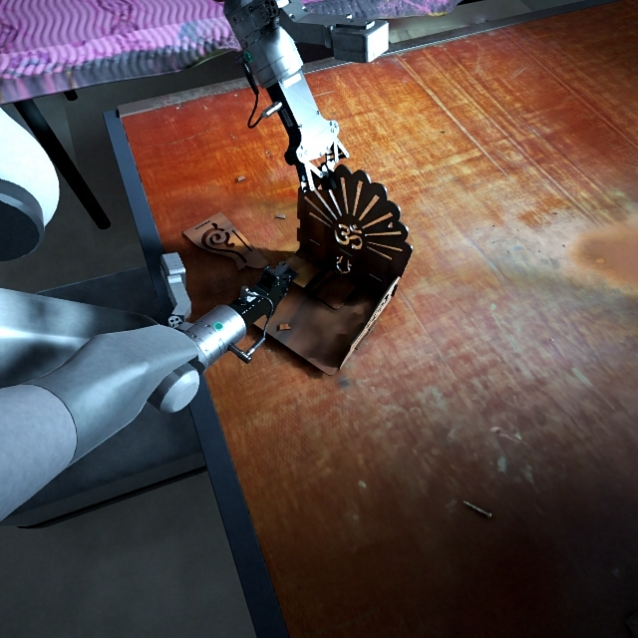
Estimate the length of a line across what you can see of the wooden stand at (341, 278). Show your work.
Real size: about 29.3 cm
Edge pixels: (320, 370), (366, 172)
Size in the image = sqrt((366 - 320)^2 + (370 - 172)^2) = 203 px
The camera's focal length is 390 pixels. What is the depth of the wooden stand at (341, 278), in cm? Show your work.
Depth = focal length * real size / size in the image = 390 * 29.3 / 203 = 56.3 cm
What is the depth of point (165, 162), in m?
0.807
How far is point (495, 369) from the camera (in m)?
0.624
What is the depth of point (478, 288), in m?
0.694
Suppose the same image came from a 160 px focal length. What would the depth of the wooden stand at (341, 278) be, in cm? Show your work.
Depth = focal length * real size / size in the image = 160 * 29.3 / 203 = 23.1 cm
